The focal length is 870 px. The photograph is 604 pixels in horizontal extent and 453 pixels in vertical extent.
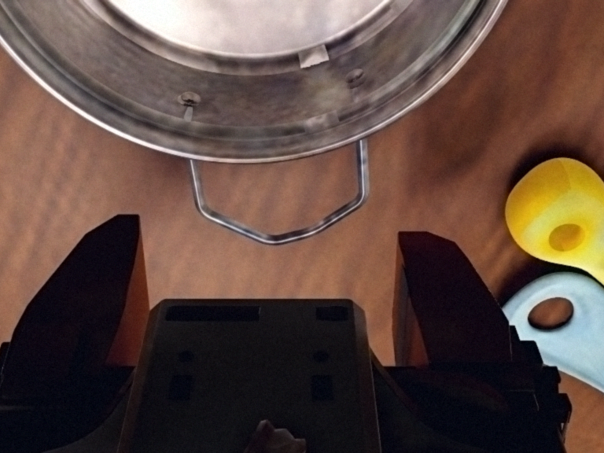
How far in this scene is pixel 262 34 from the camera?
187 mm

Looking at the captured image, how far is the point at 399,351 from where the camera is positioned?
169 millimetres

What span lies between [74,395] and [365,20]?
99mm

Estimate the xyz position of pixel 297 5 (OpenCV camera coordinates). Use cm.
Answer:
(-0.1, -4.7, 18.4)

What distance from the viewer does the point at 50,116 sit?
0.200 metres

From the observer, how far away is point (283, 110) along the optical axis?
0.176 meters

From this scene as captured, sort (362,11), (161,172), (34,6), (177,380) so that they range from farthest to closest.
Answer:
(161,172)
(362,11)
(34,6)
(177,380)

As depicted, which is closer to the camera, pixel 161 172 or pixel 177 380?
pixel 177 380

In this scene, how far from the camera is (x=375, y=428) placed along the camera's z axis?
0.097m

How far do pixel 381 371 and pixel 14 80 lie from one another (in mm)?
121

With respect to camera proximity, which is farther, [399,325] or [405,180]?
[405,180]

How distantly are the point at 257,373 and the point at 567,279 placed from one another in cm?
13.2

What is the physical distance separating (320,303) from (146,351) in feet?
0.076

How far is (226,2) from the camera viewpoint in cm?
18.3

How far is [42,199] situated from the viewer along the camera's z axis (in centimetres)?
21.1

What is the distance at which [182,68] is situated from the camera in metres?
0.186

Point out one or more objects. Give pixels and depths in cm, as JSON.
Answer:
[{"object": "yellow knife", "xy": [544, 208], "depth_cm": 19.0}]

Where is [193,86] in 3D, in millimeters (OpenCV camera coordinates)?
(-23, -29, 182)
